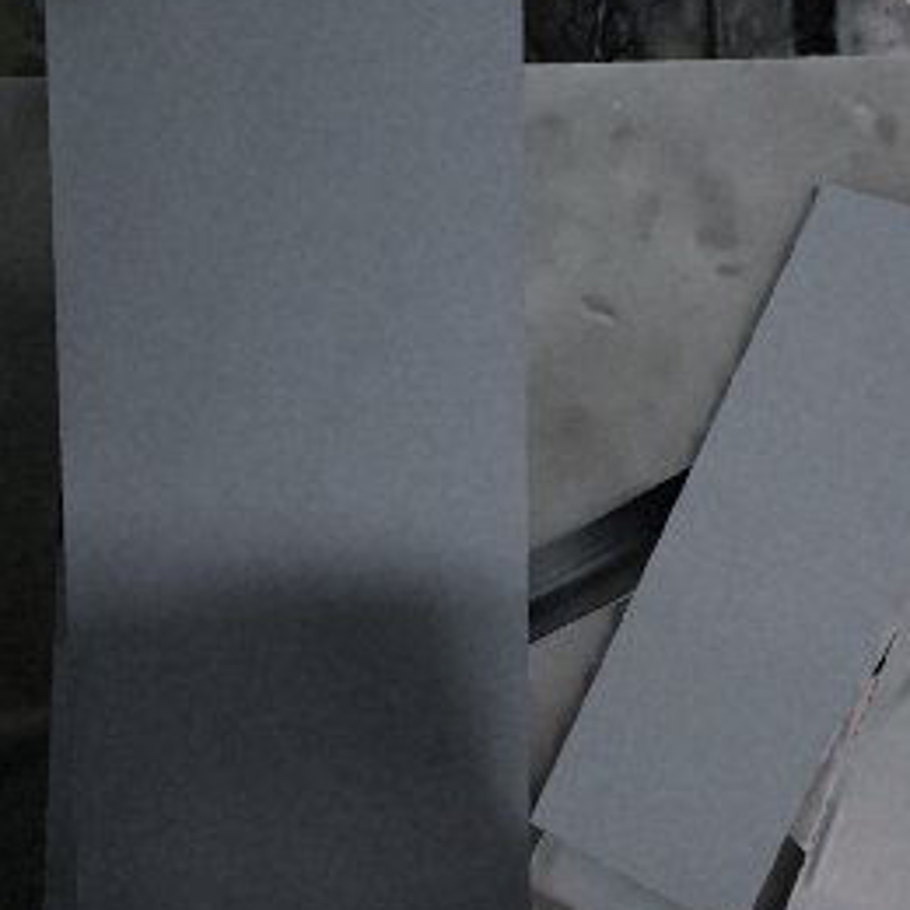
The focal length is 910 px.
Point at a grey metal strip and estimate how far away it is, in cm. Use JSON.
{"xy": [243, 848], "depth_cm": 7.2}
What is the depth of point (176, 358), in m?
0.07
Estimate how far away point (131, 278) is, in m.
0.07
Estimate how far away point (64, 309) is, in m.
0.07
